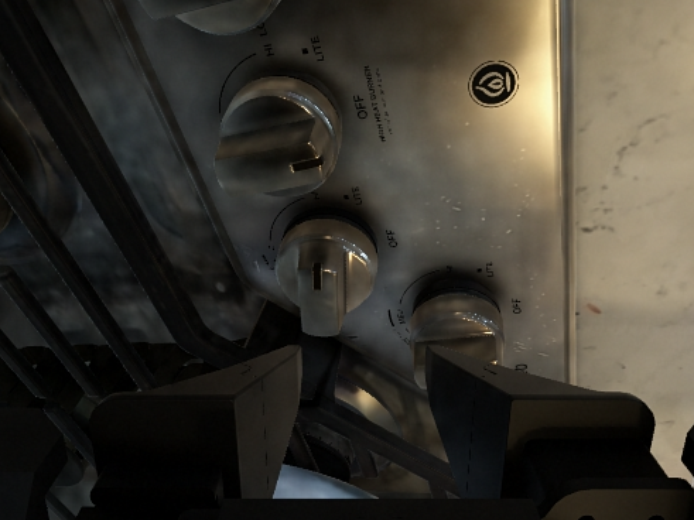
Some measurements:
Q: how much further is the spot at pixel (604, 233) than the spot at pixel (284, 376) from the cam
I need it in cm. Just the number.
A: 10.1
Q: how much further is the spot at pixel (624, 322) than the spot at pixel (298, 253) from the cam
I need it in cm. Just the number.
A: 4.7
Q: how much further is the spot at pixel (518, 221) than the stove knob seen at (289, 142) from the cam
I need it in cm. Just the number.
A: 5.5
